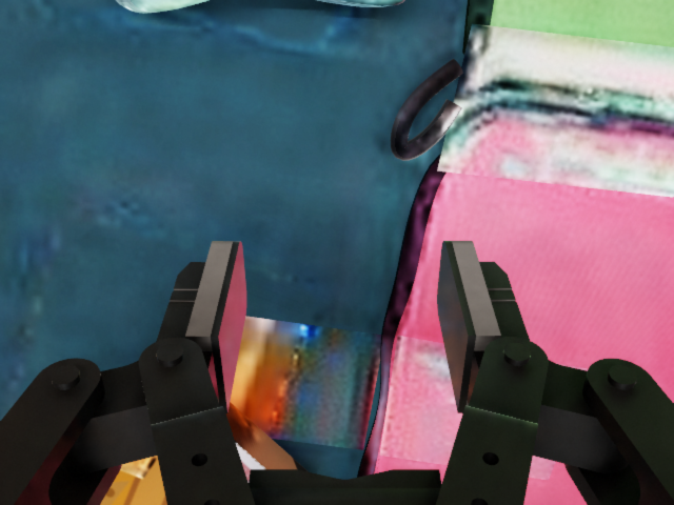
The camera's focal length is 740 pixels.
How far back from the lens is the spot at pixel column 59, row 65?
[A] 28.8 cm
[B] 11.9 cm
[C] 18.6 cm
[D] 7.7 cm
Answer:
A
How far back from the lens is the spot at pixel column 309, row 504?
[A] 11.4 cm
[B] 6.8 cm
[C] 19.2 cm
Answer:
A
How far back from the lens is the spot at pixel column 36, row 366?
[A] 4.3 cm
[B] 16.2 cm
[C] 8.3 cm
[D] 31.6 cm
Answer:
D
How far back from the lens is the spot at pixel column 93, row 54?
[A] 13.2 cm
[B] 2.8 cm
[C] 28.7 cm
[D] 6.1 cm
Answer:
C
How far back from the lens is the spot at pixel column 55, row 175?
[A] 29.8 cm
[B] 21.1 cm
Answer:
A
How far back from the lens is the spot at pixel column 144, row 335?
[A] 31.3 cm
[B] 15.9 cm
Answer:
A
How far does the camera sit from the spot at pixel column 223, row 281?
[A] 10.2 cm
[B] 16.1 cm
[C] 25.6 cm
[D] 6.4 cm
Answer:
B
